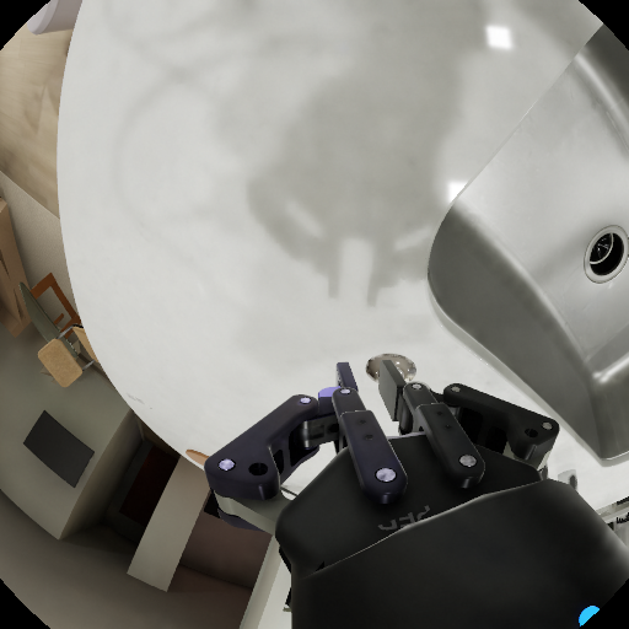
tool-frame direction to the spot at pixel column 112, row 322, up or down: down
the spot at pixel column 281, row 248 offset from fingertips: 5.2 cm left / 7.6 cm up / 4.9 cm forward
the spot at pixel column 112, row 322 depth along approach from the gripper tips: 19.0 cm
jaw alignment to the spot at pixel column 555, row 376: 34.8 cm right / 9.1 cm down
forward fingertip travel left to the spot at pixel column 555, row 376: 12.7 cm
